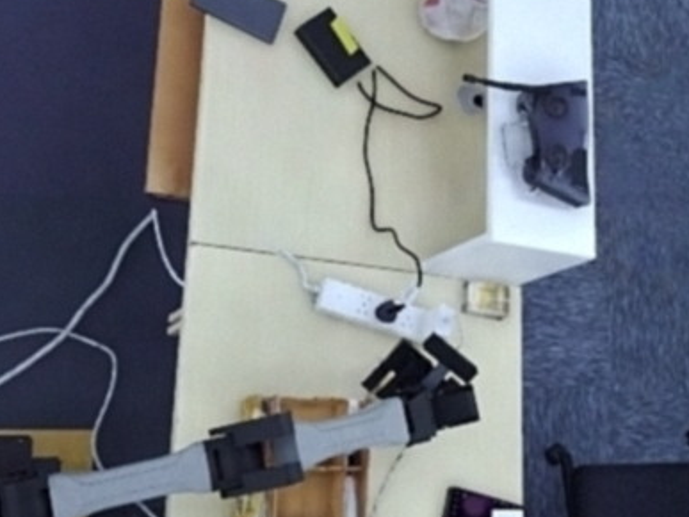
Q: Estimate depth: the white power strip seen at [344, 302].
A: Roughly 1.79 m from the viewpoint.
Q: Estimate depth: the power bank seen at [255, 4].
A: Roughly 1.85 m from the viewpoint.
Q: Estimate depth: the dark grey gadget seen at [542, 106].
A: Roughly 1.70 m from the viewpoint.
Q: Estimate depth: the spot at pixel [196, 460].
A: Roughly 1.42 m from the viewpoint.
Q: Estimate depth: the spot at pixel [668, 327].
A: Roughly 3.02 m from the viewpoint.
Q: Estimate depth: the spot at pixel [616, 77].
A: Roughly 3.13 m from the viewpoint.
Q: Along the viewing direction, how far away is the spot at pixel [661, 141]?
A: Roughly 3.15 m from the viewpoint.
